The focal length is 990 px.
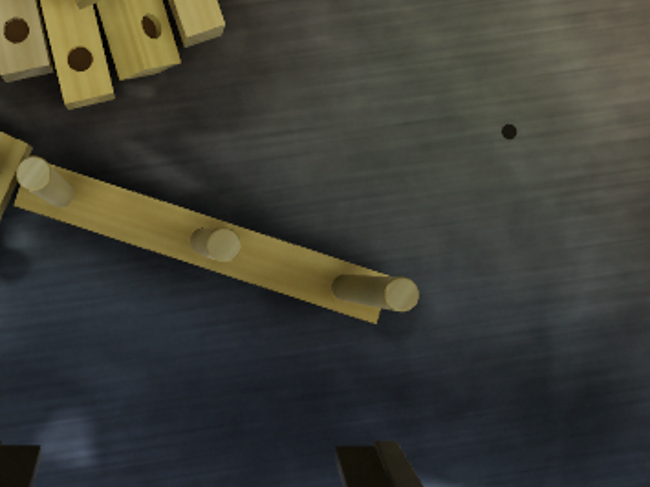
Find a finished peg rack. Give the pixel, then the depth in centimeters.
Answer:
(96, 202), 34.1 centimeters

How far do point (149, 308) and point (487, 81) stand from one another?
0.499 ft

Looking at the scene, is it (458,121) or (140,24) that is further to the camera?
(458,121)

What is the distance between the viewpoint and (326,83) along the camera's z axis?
0.371m

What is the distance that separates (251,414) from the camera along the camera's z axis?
365 mm

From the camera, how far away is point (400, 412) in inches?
14.75

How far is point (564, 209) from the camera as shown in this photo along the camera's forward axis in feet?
1.267

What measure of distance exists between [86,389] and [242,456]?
6.2 cm

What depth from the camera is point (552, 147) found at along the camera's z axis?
38.5 centimetres

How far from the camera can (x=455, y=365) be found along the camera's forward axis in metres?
0.378

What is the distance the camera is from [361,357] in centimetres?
37.2

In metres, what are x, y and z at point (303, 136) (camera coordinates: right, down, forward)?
(-0.008, -0.040, 0.369)

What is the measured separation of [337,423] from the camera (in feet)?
1.216

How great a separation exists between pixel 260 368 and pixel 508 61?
5.80 inches

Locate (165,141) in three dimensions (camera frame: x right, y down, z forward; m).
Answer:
(-0.059, -0.037, 0.360)

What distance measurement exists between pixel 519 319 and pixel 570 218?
0.139ft
